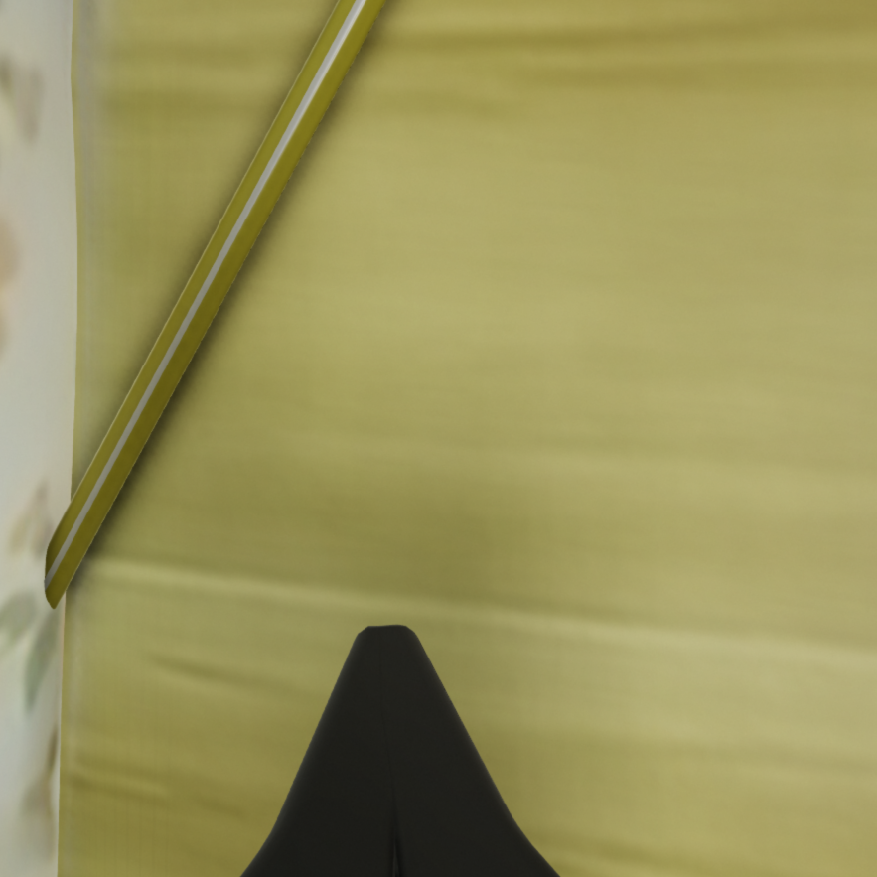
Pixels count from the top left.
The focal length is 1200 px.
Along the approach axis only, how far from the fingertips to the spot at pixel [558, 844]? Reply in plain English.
About 0.054 m along the axis.
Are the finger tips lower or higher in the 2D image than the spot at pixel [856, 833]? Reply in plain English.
In the 2D image, the finger tips appear higher than the spot at pixel [856, 833].
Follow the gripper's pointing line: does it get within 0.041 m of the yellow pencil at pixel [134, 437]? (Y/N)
N
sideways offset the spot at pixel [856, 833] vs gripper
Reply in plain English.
0.077 m right or so.
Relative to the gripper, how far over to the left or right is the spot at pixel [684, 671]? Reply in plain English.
Approximately 0.051 m right.
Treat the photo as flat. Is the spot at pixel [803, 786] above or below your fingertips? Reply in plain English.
In the photo, the spot at pixel [803, 786] is below the fingertips.
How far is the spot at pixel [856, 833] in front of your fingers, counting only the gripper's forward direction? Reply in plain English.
Around 0.043 m to go.
